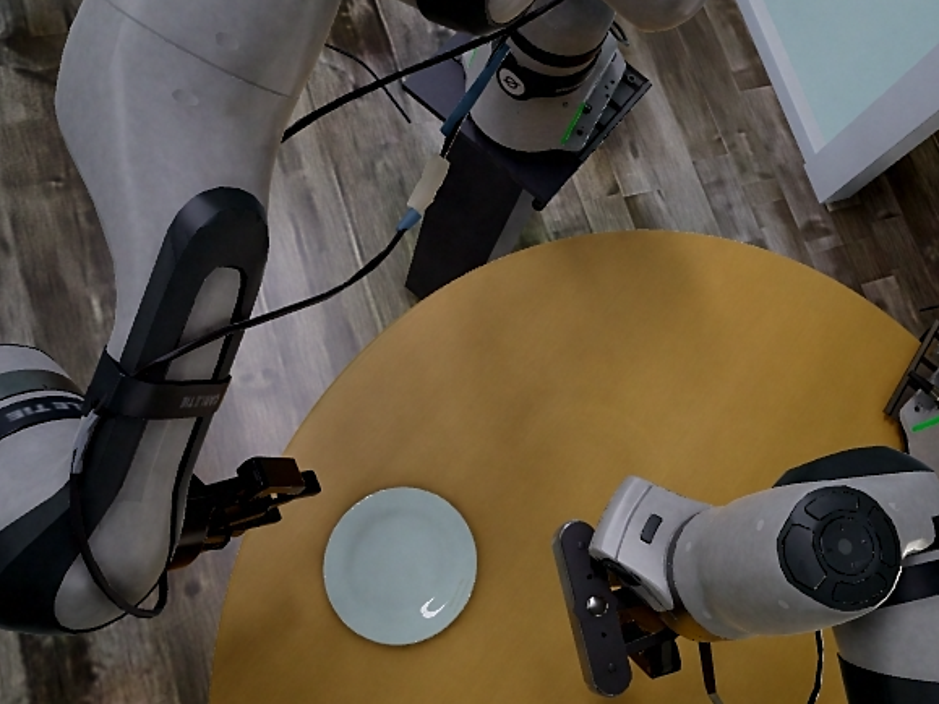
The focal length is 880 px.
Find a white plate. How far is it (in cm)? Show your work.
Pixel: (430, 558)
Endpoints: (344, 622), (457, 509)
Size in pixels = √((457 − 344)² + (622 − 509)²) = 160 px
Physical size ≈ 15.7 cm
Distance = focal length × physical size ÷ size in pixels = 880 × 15.7 ÷ 160 = 86.3 cm
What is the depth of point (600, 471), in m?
1.005
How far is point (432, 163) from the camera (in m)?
0.625
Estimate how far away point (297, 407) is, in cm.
168.9
